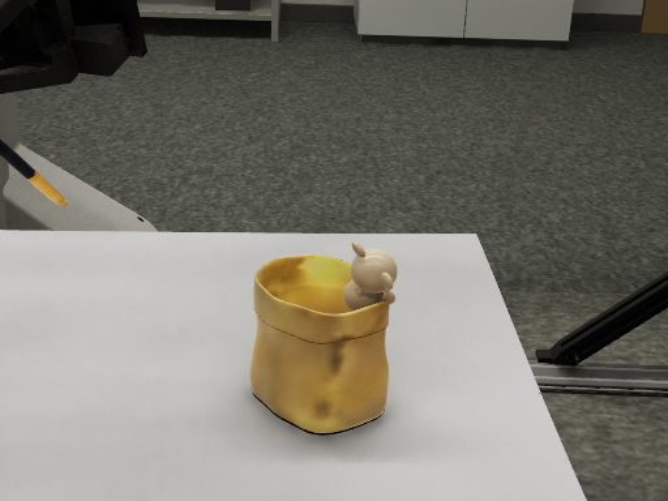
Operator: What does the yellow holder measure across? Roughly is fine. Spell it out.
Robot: Three inches
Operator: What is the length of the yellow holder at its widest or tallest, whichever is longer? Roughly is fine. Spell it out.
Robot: Four inches
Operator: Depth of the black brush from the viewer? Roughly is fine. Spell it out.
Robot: Twenty inches
